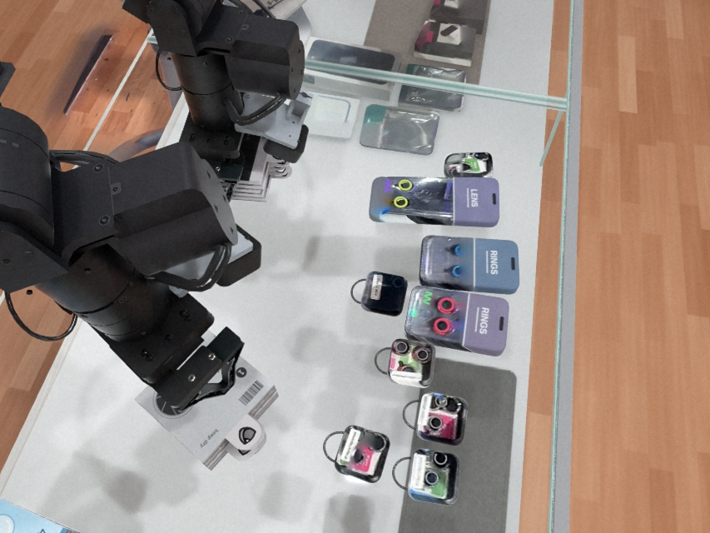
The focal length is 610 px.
[request] What is the depth value of pixel [268, 122]?
A: 4.229m
B: 2.280m
C: 0.663m
D: 1.229m
[reply] C
[request] Which one is closer up, pixel [98, 308] or pixel [63, 272]?
A: pixel [63, 272]
B: pixel [98, 308]
[reply] A
[request] Is distance camera to pixel [227, 416] smaller than 1m?
A: Yes
B: No
[reply] A
[request] Pixel [300, 76] — depth?
A: 0.616m
B: 0.322m
[reply] A
[request] For the log: distance between pixel [156, 191] and pixel [172, 18]?
A: 0.168m
B: 0.255m
[reply] B
